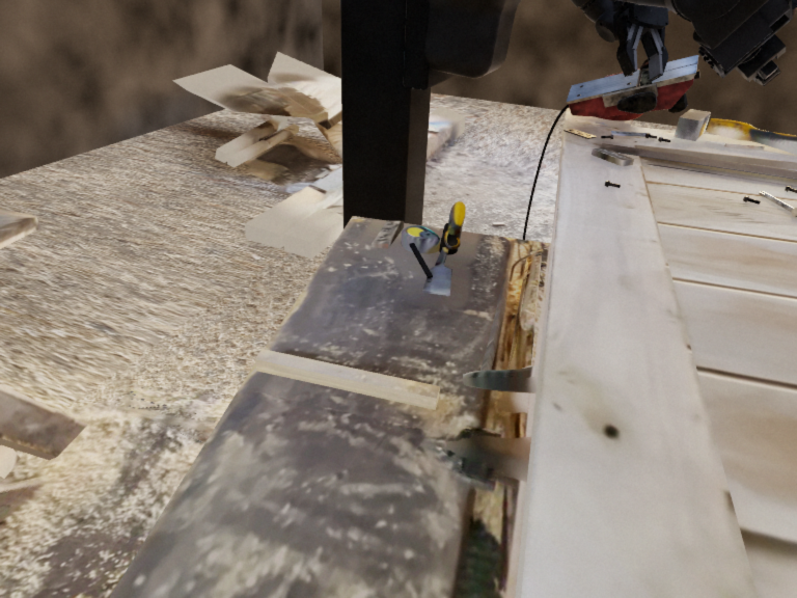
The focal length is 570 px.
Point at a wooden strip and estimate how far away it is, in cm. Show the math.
Location: (289, 362)
Edge pixels: (255, 358), (438, 398)
Size in pixels = √((438 - 255)² + (398 - 358)²) = 187 px
True size ≈ 26.3 cm
Distance from the camera = focal length · true size / size in pixels = 570 · 26.3 / 187 = 80.2 cm
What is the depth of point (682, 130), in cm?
120.9
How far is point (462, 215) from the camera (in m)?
1.121
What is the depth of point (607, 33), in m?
1.368
